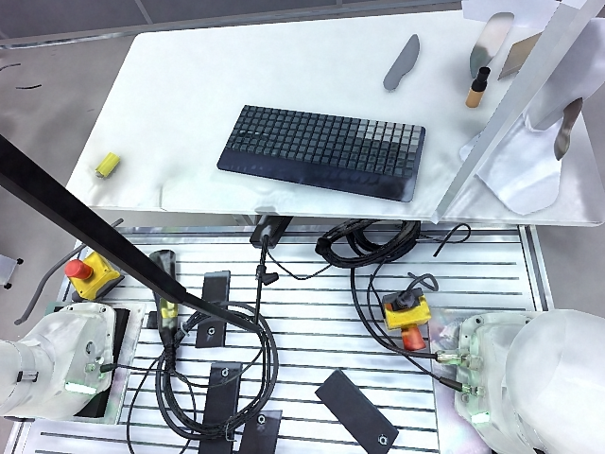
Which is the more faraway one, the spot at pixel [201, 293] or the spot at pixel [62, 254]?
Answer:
spot at pixel [62, 254]
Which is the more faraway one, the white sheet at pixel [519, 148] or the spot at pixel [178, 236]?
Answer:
spot at pixel [178, 236]
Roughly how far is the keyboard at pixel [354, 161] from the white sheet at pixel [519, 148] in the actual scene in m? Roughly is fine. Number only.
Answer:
0.32
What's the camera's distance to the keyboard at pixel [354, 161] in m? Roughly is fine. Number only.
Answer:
0.72
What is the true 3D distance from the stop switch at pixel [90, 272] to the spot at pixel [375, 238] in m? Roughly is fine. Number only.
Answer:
0.61
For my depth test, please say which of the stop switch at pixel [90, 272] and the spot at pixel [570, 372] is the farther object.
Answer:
stop switch at pixel [90, 272]
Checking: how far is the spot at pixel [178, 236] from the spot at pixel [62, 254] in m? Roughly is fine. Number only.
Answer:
1.34
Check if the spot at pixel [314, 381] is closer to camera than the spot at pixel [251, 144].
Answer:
Yes.
